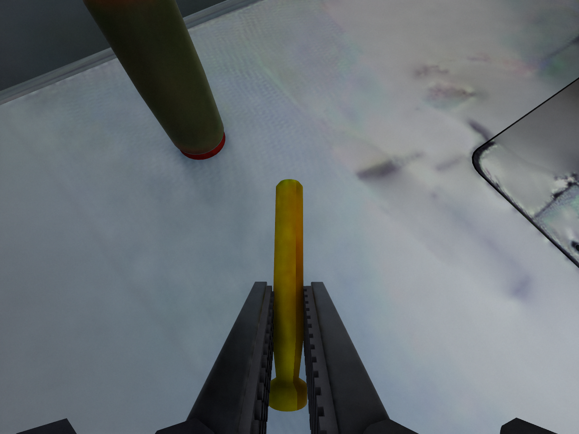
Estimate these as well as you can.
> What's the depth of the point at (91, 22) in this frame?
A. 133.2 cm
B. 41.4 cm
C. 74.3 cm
B
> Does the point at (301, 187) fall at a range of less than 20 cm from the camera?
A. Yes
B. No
A
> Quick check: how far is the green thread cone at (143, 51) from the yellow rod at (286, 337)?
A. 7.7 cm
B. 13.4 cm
B
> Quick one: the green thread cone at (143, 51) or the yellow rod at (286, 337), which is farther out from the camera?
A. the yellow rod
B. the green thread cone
B
